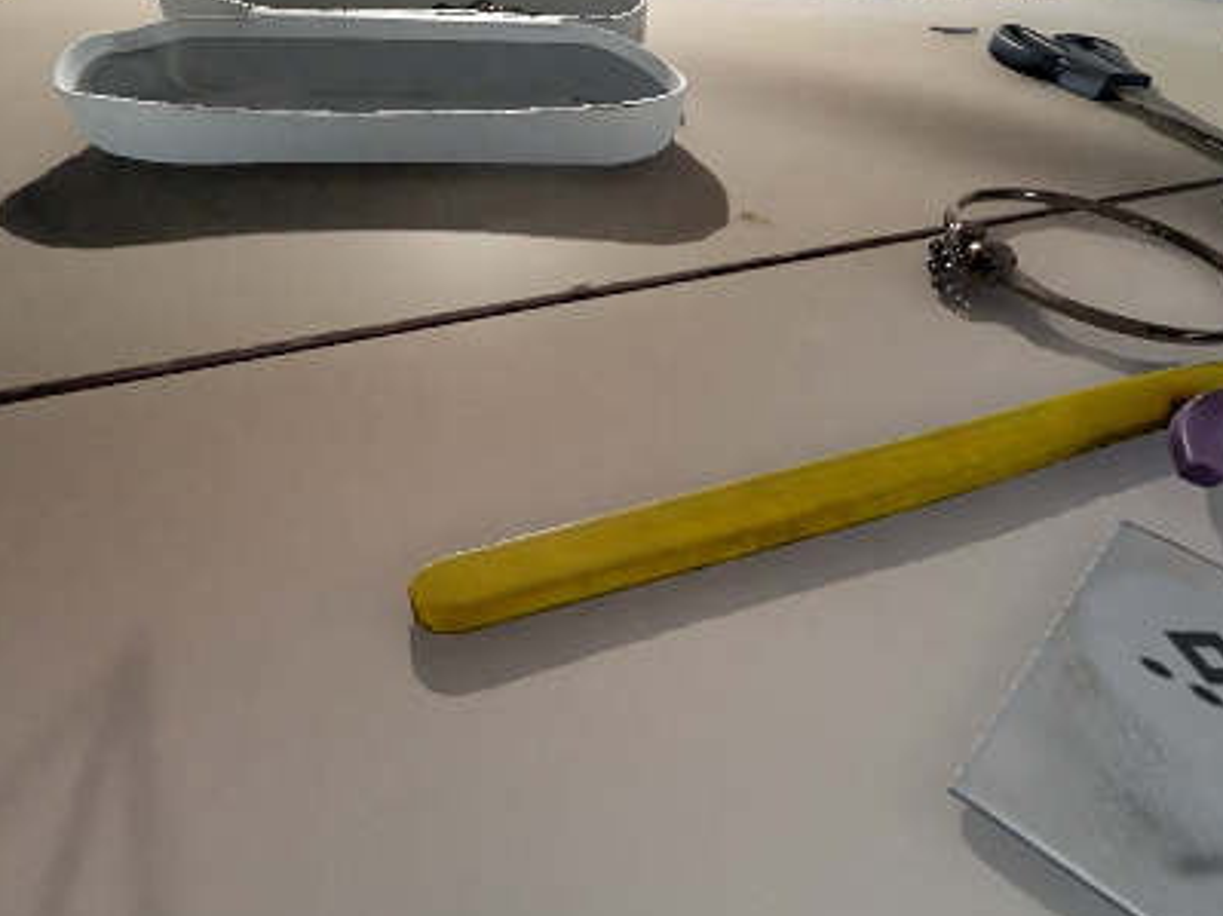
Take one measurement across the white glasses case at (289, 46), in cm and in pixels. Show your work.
True size: about 15.8 cm
Opposite edges: (70, 45), (649, 49)
Apparent size = sqrt((649 - 70)^2 + (49 - 45)^2) = 579 px
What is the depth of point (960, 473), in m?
0.094
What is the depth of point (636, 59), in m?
0.198
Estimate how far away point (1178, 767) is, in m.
0.067
